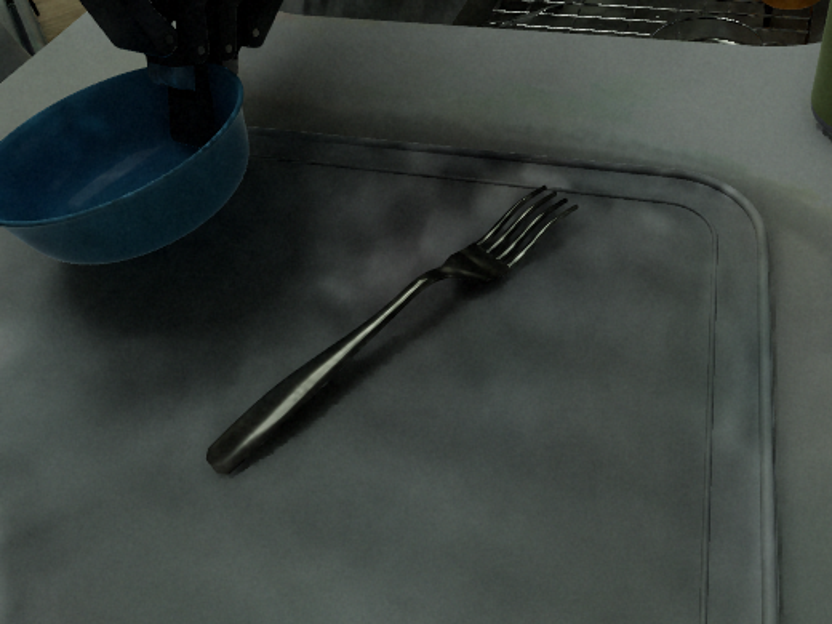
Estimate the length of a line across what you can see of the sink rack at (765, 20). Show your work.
Real size ≈ 12.1 cm
Opposite edges: (694, 17), (811, 27)
Size in the image = √((811 - 694)² + (27 - 17)²) = 117 px
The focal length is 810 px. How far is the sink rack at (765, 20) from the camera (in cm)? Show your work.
Distance = focal length × real size / size in the image = 810 × 12.1 / 117 = 83.8 cm
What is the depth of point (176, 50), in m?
0.35
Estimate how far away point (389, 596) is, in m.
0.25
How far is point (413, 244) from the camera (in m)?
0.36
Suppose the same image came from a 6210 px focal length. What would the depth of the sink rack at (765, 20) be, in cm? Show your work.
Distance = focal length × real size / size in the image = 6210 × 12.1 / 117 = 642.2 cm
